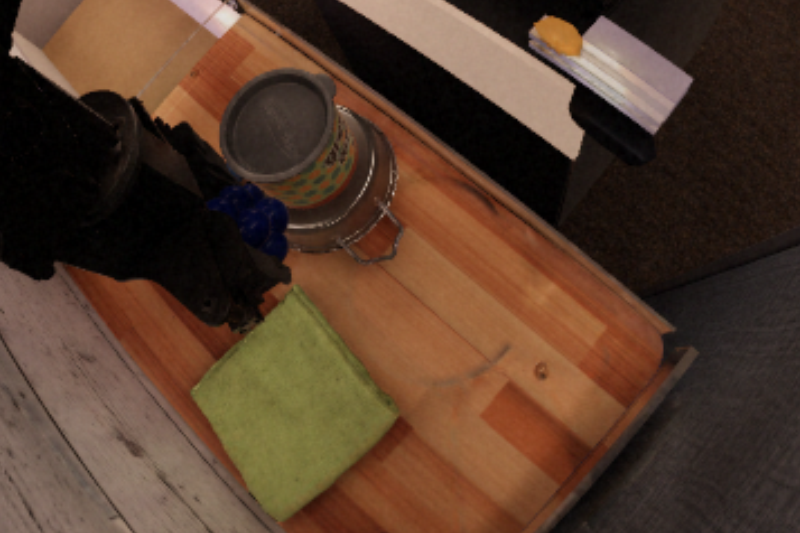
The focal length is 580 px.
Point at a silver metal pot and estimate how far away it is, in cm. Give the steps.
Location: (323, 234)
Endpoints: (331, 252), (385, 135)
Size in the image = √((385 - 331)² + (252 - 135)²) = 129 px
True size ≈ 8.2 cm
Distance = focal length · true size / size in the image = 580 · 8.2 / 129 = 36.9 cm
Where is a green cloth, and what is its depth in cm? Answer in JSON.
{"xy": [305, 390], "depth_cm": 32.9}
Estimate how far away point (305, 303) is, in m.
0.343
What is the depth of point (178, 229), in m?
0.186
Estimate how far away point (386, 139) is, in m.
0.366
